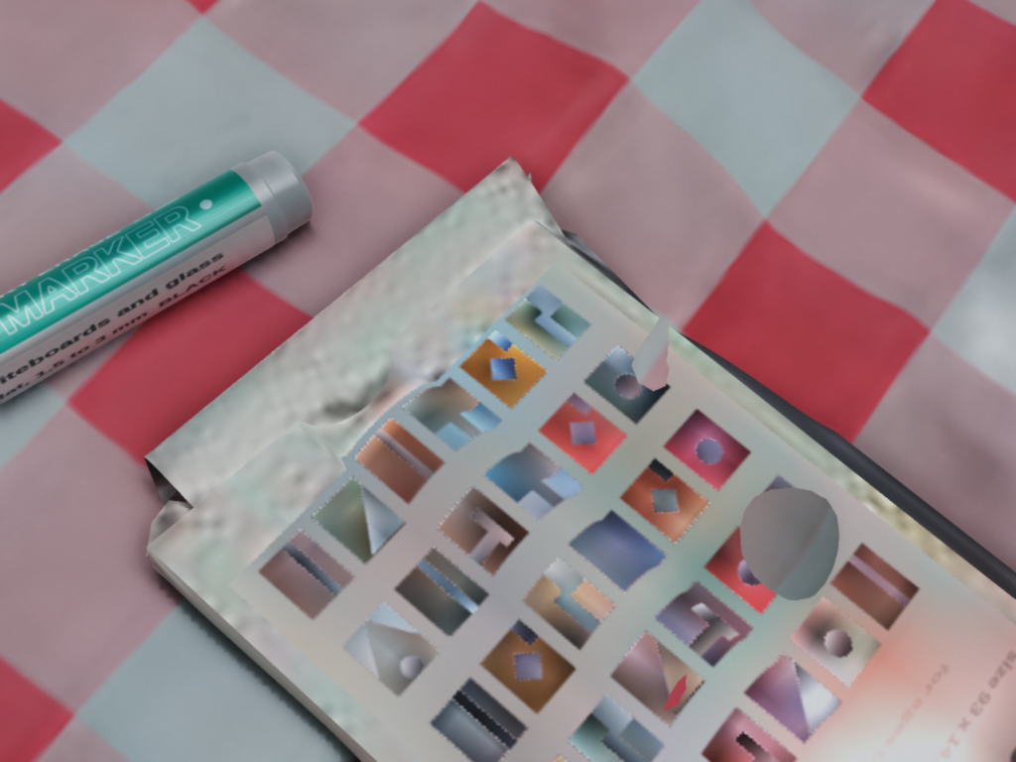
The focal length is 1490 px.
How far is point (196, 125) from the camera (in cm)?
29.9
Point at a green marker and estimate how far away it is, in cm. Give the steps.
Location: (250, 215)
Edges: (116, 231), (162, 310)
Size in the image = √((162 − 116)² + (310 − 231)²) = 91 px
Physical size ≈ 1.6 cm
Depth = focal length × physical size / size in the image = 1490 × 1.6 / 91 = 26.2 cm
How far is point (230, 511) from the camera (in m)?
0.252
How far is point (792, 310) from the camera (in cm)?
29.4
